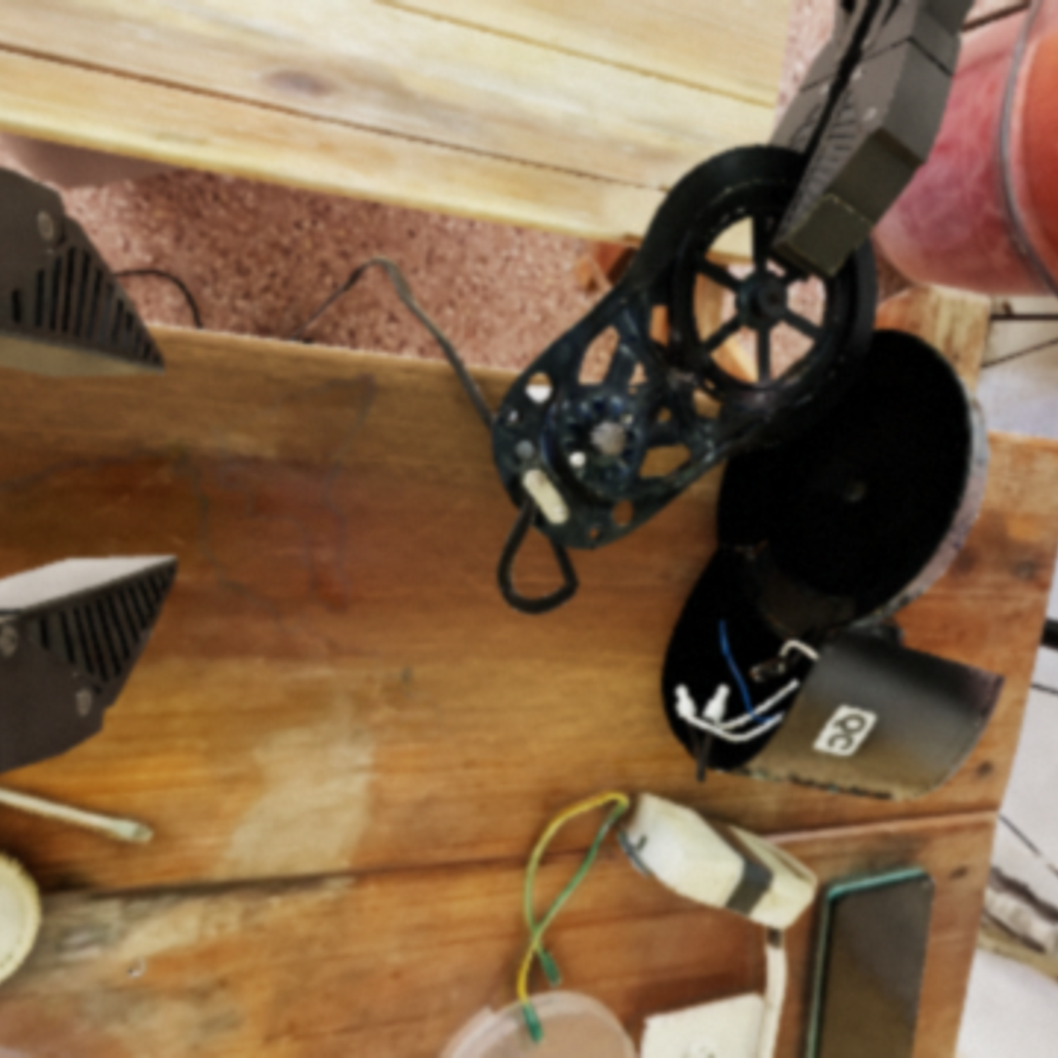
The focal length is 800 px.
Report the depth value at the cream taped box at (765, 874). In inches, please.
Around 15.1 in.

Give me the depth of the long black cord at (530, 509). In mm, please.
The long black cord at (530, 509) sits about 282 mm away.

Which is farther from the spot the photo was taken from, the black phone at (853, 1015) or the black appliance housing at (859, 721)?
Looks like the black phone.

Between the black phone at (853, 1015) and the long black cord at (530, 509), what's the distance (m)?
Approximately 0.415 m.

